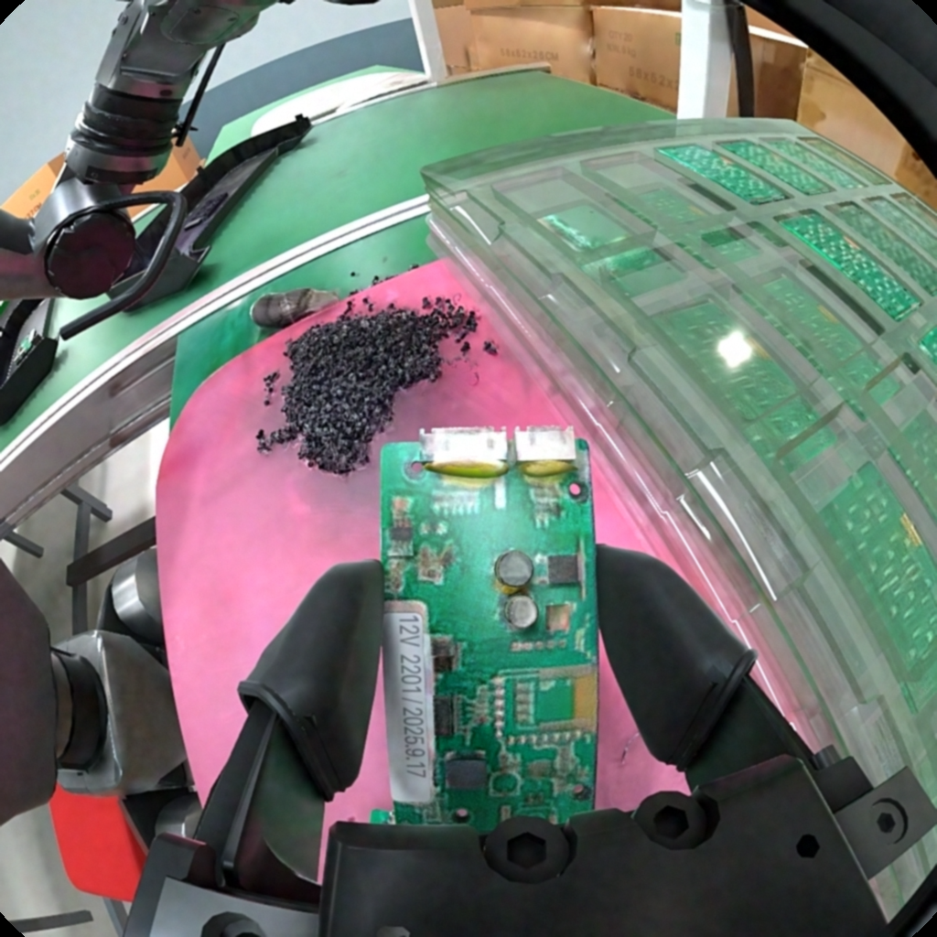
* **the tray @ (663, 290) in-plane end effector correction:** right: 9.4 centimeters; up: 6.5 centimeters
* **fingertips to the tray @ (663, 290) along approach axis:** 11.1 centimeters
